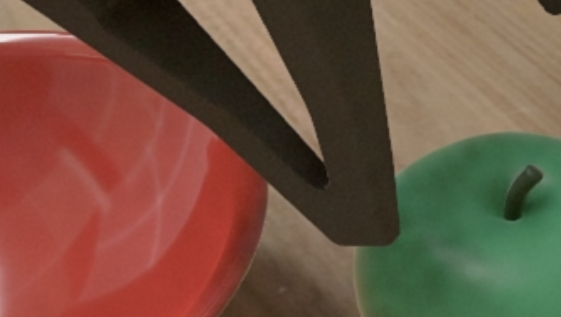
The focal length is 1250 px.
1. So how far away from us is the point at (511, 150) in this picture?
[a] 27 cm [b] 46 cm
[a]
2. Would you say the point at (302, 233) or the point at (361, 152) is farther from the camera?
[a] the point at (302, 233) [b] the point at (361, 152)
[a]
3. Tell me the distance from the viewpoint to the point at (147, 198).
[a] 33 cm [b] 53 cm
[a]
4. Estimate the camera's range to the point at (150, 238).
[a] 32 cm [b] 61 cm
[a]
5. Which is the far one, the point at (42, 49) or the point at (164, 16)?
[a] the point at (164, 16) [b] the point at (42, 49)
[b]
